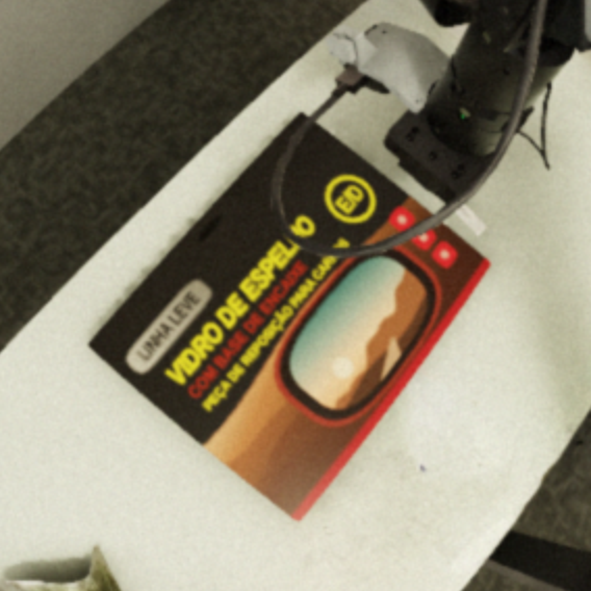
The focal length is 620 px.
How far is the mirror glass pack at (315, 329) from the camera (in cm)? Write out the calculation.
Physical size ≈ 18.9 cm
Edges: (190, 229), (398, 395)
Size in the image = sqrt((398 - 190)^2 + (395 - 229)^2) = 266 px
Distance = focal length * physical size / size in the image = 620 * 18.9 / 266 = 44.1 cm
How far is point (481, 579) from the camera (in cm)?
151.6
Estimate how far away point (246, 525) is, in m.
0.411
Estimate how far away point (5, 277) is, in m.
1.619
